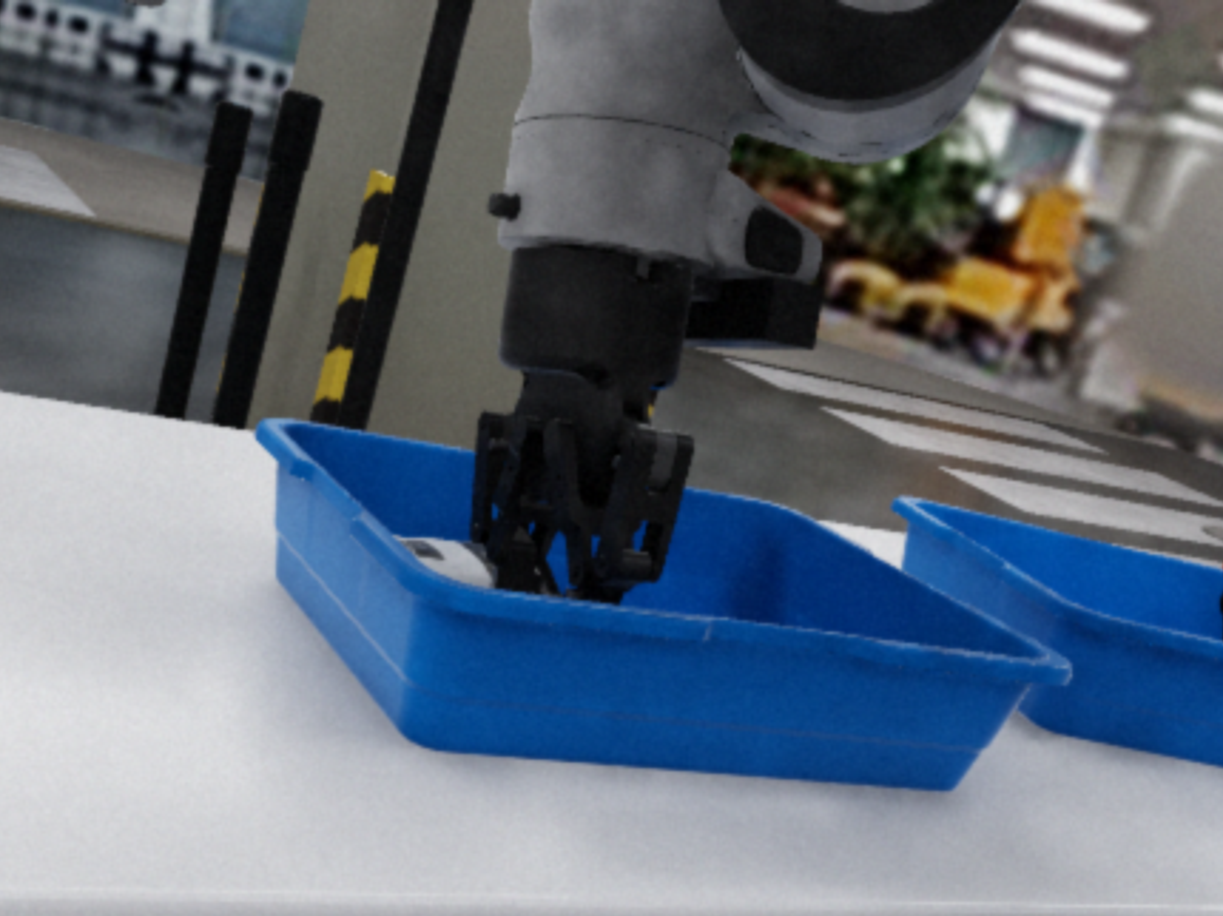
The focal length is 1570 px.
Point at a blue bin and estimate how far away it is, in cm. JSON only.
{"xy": [800, 601], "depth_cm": 84.6}
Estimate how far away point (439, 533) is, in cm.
80.0
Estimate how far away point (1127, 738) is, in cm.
85.1
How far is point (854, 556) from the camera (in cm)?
81.9
